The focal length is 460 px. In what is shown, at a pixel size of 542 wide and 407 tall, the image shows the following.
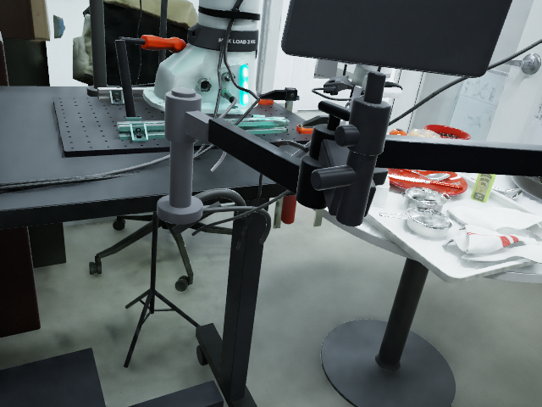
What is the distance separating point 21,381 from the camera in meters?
1.158

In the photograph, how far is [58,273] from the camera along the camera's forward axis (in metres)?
1.911

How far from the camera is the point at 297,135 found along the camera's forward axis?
874 millimetres

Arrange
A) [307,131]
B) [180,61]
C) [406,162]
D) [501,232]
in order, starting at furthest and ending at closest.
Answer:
[501,232], [307,131], [180,61], [406,162]

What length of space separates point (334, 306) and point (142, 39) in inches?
56.62

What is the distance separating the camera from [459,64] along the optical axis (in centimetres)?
28.1

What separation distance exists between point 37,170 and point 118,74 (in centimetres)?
131.8

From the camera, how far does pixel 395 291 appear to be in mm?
2078

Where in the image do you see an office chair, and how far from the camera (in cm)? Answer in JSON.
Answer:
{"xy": [142, 231], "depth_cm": 205.3}

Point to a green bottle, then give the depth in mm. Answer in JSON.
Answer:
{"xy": [481, 193], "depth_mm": 1210}

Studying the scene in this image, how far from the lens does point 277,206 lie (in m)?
1.204

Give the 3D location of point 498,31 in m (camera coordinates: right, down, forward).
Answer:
(0.134, -0.101, 0.269)

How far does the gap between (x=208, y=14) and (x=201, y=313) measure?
4.133ft

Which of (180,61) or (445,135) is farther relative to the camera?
(445,135)

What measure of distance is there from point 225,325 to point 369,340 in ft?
2.365

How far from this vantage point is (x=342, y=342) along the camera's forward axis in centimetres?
171.3

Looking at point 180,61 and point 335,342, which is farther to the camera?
point 335,342

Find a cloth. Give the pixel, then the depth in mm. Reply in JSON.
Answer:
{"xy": [475, 242], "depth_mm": 901}

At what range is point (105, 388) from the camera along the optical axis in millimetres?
1430

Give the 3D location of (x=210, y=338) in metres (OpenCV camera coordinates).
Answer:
(-0.202, 0.450, 1.525)
